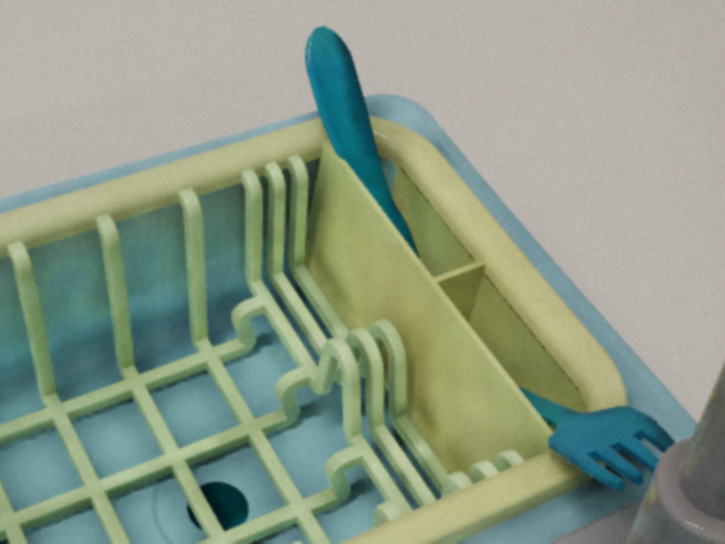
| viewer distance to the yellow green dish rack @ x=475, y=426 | 36.4 cm |
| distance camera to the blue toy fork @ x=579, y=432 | 32.8 cm |
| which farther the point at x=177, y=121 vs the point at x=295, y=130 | the point at x=177, y=121 |
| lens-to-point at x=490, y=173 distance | 55.3 cm |
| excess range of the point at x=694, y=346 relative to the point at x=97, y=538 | 11.8 cm |
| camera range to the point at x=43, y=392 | 40.1 cm |
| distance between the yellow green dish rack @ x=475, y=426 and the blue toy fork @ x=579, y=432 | 4.2 cm |
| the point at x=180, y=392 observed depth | 41.7 cm |
